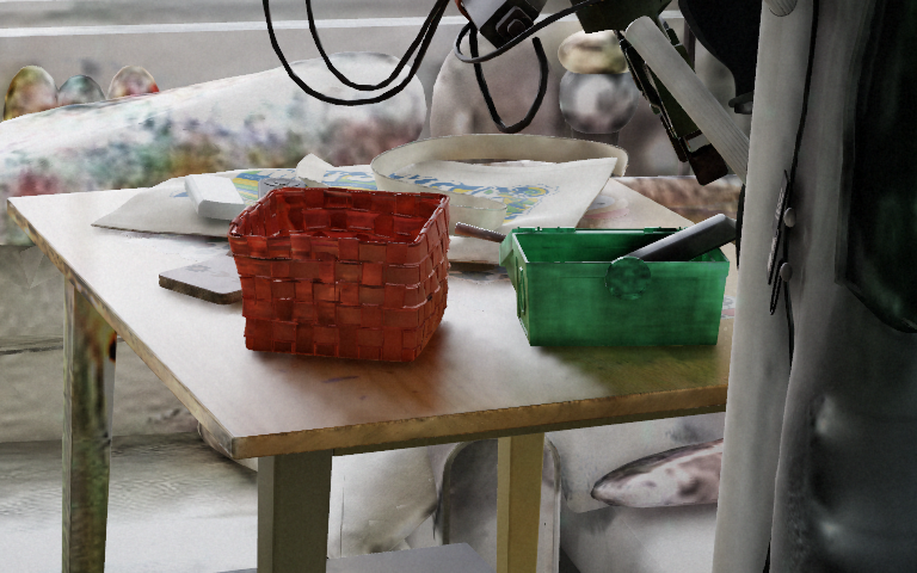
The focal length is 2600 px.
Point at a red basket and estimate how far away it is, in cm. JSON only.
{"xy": [337, 265], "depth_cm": 168.5}
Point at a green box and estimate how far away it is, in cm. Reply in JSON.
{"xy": [668, 299], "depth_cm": 174.8}
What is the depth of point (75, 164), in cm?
329.7
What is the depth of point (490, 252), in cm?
193.2
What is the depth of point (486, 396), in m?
1.648
